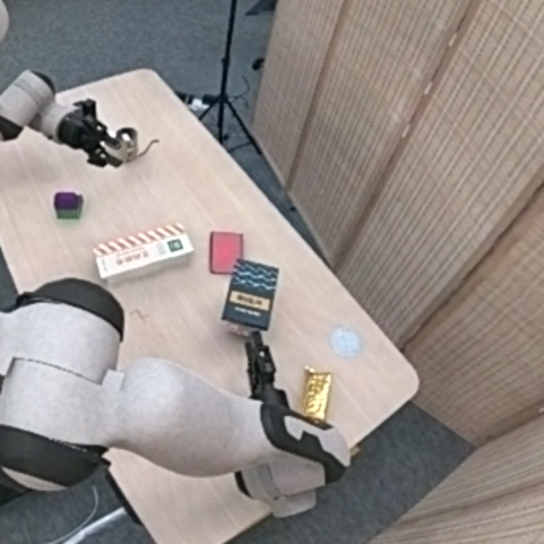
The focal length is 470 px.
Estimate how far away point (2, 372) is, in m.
0.371
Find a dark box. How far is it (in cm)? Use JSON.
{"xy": [260, 289], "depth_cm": 96.1}
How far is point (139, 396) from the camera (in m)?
0.401
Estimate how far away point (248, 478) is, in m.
0.658
